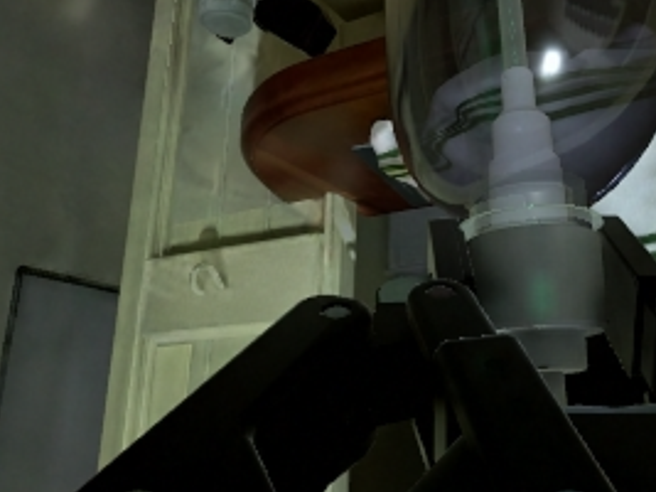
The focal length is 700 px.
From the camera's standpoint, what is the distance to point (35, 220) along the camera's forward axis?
1.78 metres

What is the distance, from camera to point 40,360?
5.718ft

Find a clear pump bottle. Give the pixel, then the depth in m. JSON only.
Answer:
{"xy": [527, 3], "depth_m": 0.119}

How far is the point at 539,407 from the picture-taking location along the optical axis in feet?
0.28

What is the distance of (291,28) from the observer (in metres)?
0.56

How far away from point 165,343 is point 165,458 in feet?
2.52

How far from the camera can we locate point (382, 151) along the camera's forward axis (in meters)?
0.55

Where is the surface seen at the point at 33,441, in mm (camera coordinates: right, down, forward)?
(-657, 442, 1705)

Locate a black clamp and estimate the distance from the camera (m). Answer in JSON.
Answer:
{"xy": [313, 30], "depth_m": 0.544}

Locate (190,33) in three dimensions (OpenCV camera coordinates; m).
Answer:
(-0.176, -0.282, 0.944)

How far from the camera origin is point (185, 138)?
2.958 feet

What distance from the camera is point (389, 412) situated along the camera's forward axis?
0.398 feet

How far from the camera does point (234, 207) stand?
822 millimetres

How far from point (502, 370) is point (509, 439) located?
0.01 meters
